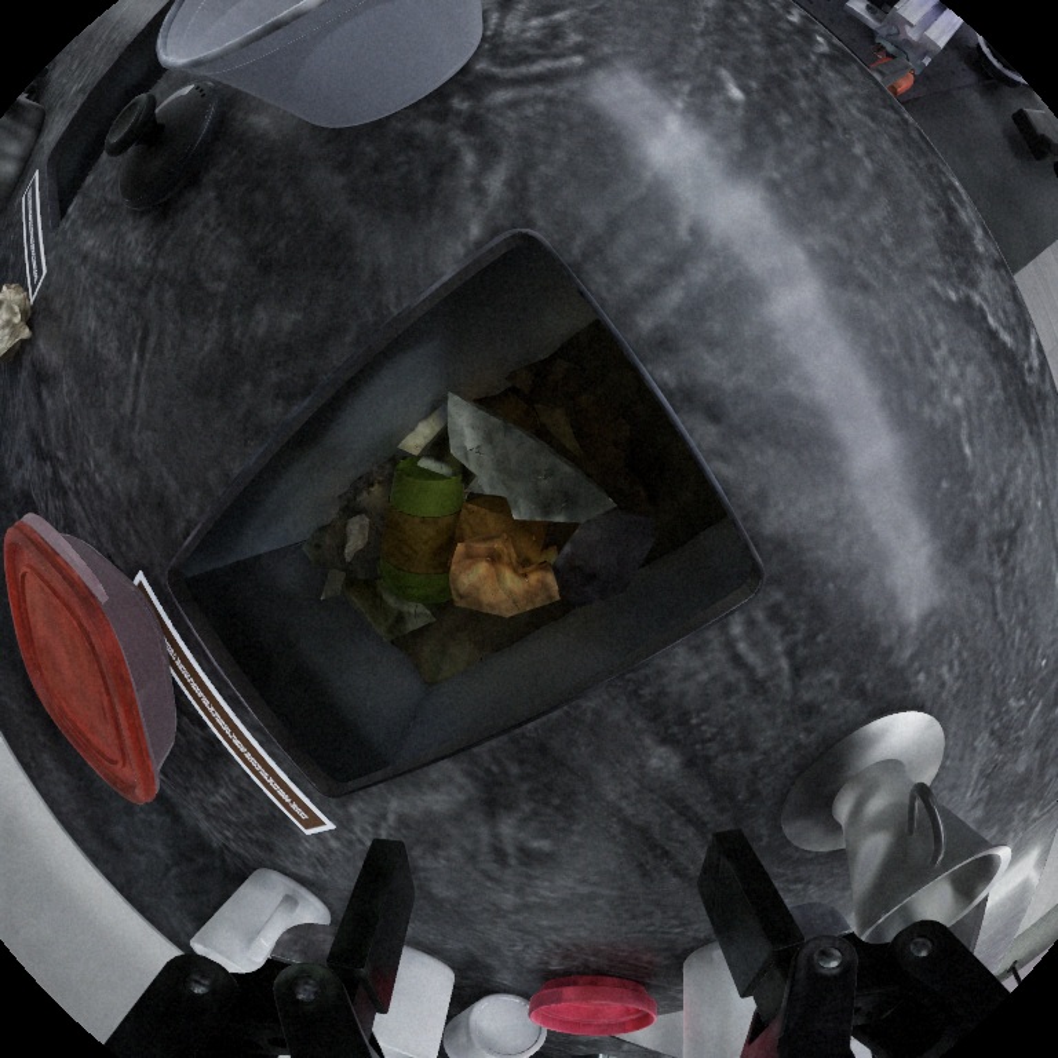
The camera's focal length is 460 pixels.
Comparing the steel dripper near (896, 805) with the crumpled orange-brown paper near (480, 564), the object at greater depth is the crumpled orange-brown paper.
Taking its longest dimension, the discarded paper near (473, 429) measures about 11.9cm.
The camera is separated from the discarded paper near (473, 429) by 31.3cm.
Straight-line distance, the discarded paper near (473, 429) to the red round lid near (605, 1000): 41.3cm.
From where the picture was taken, the red round lid near (605, 1000) is about 18.9cm away.
Of the black lid near (181, 154) and the plastic food container near (94, 569), the one nearer the lens is the black lid.
